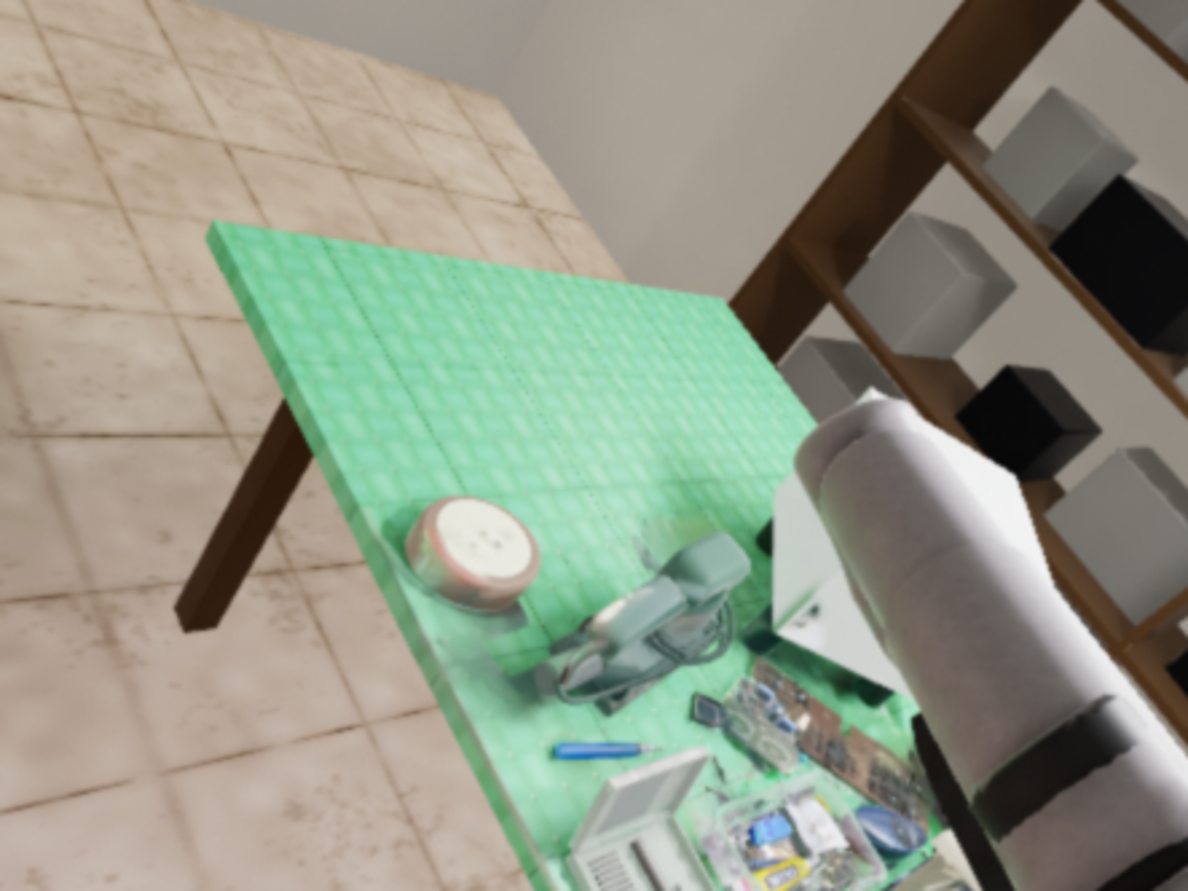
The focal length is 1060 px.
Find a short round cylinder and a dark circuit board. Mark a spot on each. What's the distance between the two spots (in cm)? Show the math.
Short round cylinder: pixel (467, 546), depth ≈ 98.6 cm
Dark circuit board: pixel (744, 699), depth ≈ 112.0 cm
Gap across the image ≈ 30.8 cm
Depth gap = 112.0 − 98.6 = 13.4 cm
Distance = √(gap across the image² + depth gap²) = √(30.8² + 13.4²) = 33.6 cm
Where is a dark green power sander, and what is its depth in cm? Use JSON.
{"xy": [626, 640], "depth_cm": 90.8}
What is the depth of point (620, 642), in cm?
90.5
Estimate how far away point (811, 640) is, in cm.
116.1
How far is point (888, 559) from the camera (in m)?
0.559
